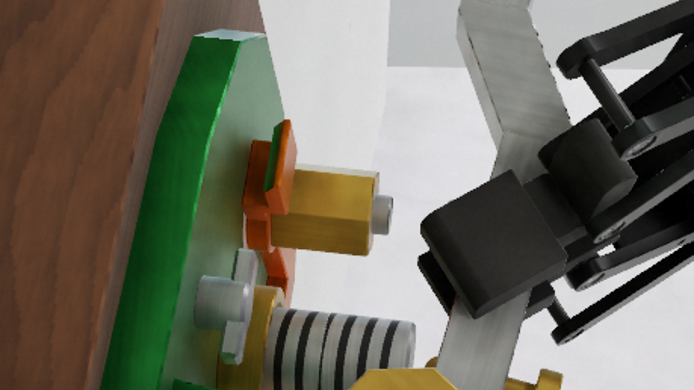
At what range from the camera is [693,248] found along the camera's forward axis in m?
0.328

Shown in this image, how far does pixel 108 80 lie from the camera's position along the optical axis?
23.7 cm

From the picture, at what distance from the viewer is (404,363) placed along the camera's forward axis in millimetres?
272

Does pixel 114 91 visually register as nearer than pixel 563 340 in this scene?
Yes

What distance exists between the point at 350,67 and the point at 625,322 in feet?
0.876

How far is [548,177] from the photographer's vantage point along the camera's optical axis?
27.8 centimetres

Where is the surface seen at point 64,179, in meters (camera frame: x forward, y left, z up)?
(0.232, 0.039, 0.002)

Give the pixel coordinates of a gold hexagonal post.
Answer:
(351, 213)

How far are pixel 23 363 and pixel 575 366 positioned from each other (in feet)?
2.285

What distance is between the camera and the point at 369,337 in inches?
10.81

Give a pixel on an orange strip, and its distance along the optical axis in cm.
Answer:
(269, 176), 27.0 cm

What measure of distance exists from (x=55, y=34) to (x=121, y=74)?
12 millimetres

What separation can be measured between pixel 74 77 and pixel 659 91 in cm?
9.8

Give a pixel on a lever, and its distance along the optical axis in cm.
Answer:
(493,49), 29.5 cm

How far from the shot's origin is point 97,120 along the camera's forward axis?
0.235 meters

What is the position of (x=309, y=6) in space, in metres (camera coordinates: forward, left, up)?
(0.599, 0.014, 0.068)

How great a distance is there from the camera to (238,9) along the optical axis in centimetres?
30.0

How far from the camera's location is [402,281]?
0.949m
